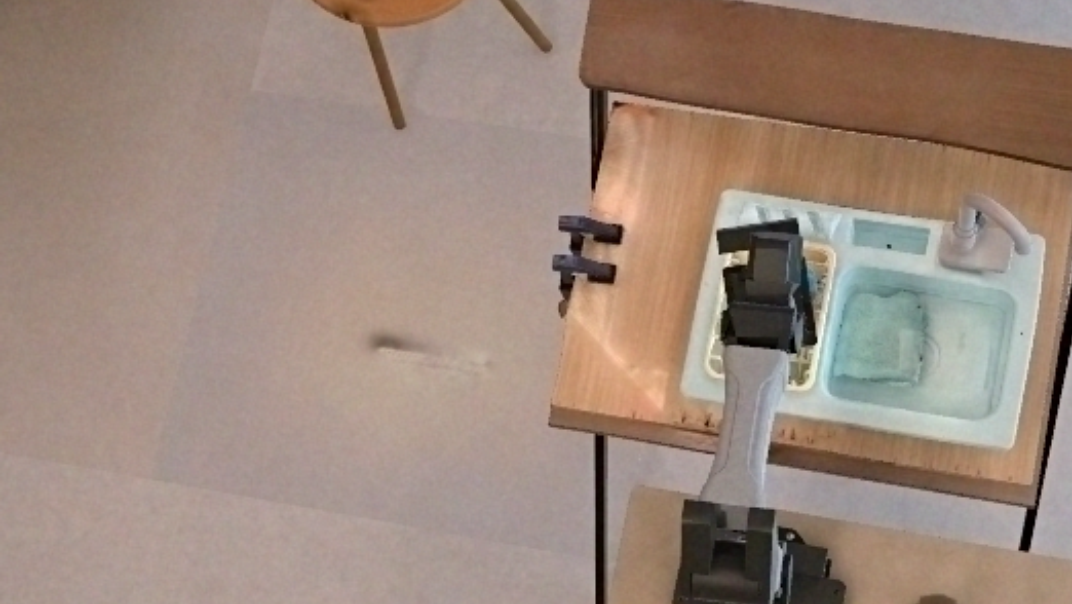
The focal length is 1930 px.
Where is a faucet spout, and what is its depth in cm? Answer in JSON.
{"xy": [1017, 231], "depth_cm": 208.4}
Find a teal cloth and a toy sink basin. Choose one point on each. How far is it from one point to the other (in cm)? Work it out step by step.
Teal cloth: at (873, 333), depth ≈ 230.3 cm
Toy sink basin: at (988, 354), depth ≈ 229.1 cm
Offset in the image plane ≈ 13.7 cm
Depth offset = 230.3 − 229.1 = 1.2 cm
Straight-line distance = √(offset in the image plane² + depth offset²) = √(13.7² + 1.2²) = 13.8 cm
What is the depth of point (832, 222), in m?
2.275
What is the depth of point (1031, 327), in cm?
223.3
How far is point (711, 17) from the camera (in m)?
2.362
